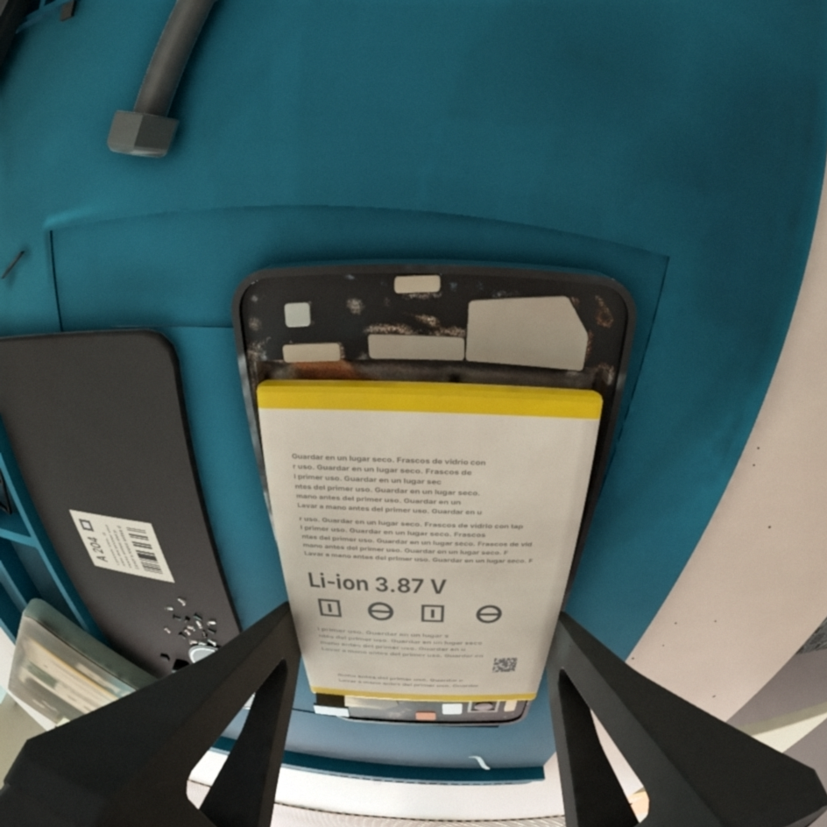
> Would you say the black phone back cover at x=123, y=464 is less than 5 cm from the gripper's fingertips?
no
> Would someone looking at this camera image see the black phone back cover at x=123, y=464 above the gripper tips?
yes
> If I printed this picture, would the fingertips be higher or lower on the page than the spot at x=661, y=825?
higher
